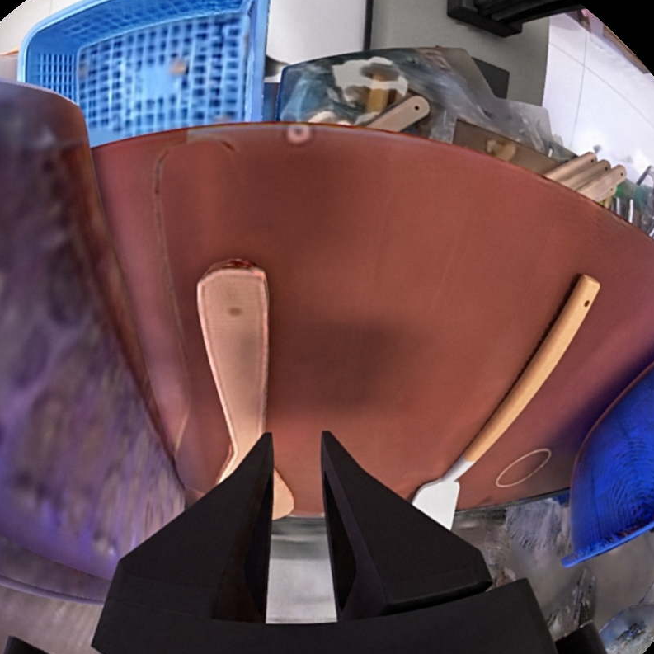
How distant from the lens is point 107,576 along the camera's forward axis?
8.0cm

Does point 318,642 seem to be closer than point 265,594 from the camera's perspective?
Yes

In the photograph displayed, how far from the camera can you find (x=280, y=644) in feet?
0.08

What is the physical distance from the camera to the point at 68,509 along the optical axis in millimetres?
68

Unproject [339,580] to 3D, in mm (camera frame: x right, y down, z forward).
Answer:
(5, 75, 71)

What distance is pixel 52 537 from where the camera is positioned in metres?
0.05

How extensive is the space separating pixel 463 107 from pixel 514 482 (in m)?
0.54

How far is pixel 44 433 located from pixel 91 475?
0.04m

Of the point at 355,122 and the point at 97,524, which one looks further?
the point at 355,122

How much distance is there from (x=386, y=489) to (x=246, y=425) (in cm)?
14.8

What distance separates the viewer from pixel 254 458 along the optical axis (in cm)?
8.0

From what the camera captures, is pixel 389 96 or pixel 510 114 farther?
pixel 510 114

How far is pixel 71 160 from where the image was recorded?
0.252 ft

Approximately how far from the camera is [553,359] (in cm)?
16.1

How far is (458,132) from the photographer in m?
0.42

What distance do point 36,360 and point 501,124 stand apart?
0.64 metres

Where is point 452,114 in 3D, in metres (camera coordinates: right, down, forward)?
(0.198, -0.332, 0.382)

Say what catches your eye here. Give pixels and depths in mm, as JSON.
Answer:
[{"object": "wooden rice paddle", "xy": [228, 312], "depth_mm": 138}, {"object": "blue round container", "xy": [619, 501], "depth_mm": 141}, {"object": "solid spatula", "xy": [441, 493], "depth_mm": 279}]
